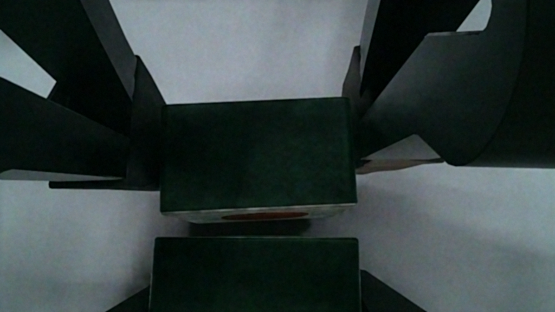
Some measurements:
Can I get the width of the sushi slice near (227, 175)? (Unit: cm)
3.6 centimetres

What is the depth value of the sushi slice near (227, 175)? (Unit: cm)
7.7 centimetres

